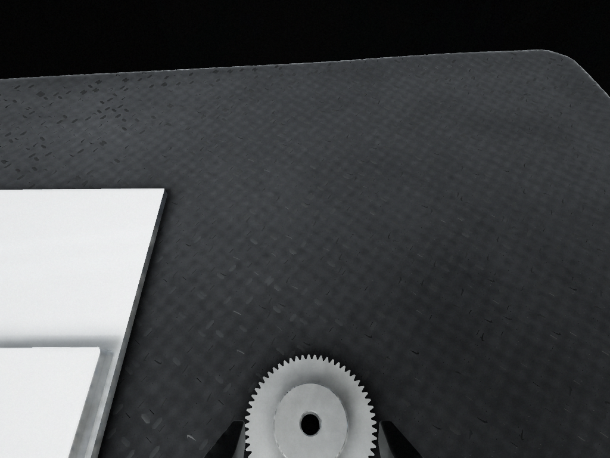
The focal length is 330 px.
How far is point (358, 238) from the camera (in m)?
0.224
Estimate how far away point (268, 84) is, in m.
0.309
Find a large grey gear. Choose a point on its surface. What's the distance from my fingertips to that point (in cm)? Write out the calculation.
Where the fingertips would meet: pixel (311, 432), depth ≈ 12.3 cm
Large grey gear: pixel (268, 413), depth ≈ 16.0 cm
Ahead = object depth − fingertip depth = 16.0 − 12.3 = 3.7 cm
Right of the fingertips ≈ -2.0 cm
Down from the fingertips ≈ 1.3 cm
Straight-line distance = √(ahead² + right² + down²) = √(3.7² + (-2.0)² + 1.3²) = 4.4 cm
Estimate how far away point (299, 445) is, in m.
0.144
